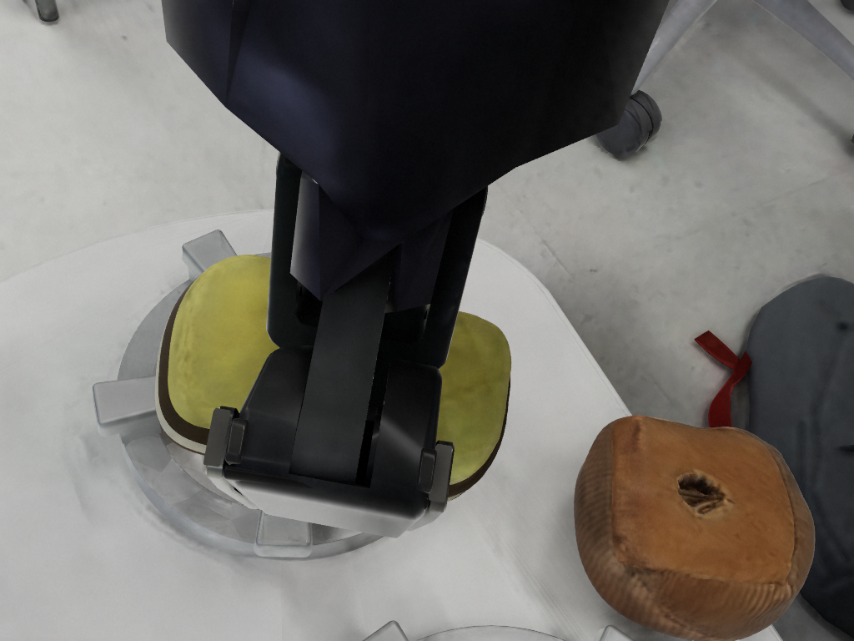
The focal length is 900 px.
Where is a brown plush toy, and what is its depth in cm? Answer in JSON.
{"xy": [677, 560], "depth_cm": 27.2}
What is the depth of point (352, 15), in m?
0.097
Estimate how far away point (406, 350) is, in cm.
17.0
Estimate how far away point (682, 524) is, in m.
0.276
